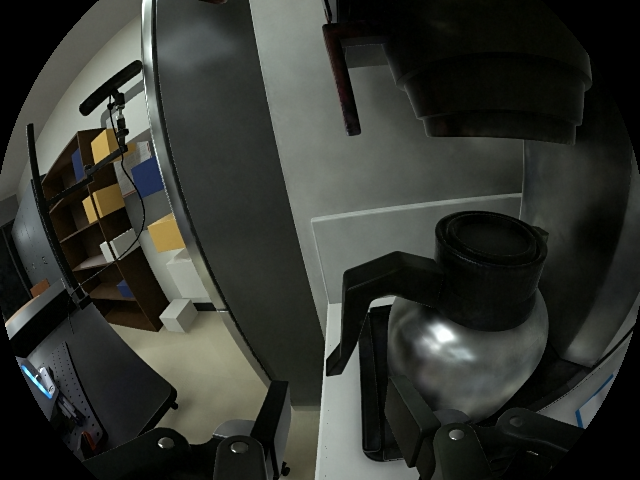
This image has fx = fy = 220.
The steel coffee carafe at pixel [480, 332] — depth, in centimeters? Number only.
11.4

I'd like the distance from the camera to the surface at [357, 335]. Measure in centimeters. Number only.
15.9

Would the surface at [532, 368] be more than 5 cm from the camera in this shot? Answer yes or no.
yes

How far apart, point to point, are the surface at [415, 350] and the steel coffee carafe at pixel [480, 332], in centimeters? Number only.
4.9

